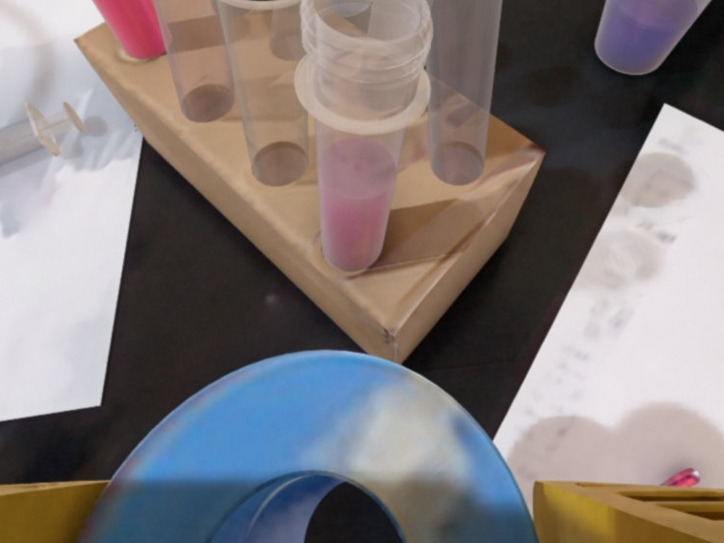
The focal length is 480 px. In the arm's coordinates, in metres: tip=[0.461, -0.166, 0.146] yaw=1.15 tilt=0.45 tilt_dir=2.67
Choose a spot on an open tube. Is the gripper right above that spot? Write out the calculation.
Open tube: pixel (346, 51)
Going straight down, the gripper lands at: (382, 495)
Offset right in the image ≈ -0.002 m
Offset up in the image ≈ 0.073 m
Image right, in the arm's axes = (cos(yaw), sin(yaw)) = (cos(1.15), sin(1.15)) = (0.408, 0.913)
Image up, in the arm's axes = (-sin(yaw), cos(yaw)) = (-0.913, 0.408)
Move = offset right × image right + offset up × image up = -0.002 × (0.408, 0.913) + 0.073 × (-0.913, 0.408) = (-0.067, 0.028) m
Target = tip + move = (0.461, -0.166) + (-0.067, 0.028) = (0.394, -0.138) m
Length of the move = √((-0.067)² + 0.028²) = 0.073 m
Lined up (within 0.02 m)? 0.073 ≥ 0.02, so no
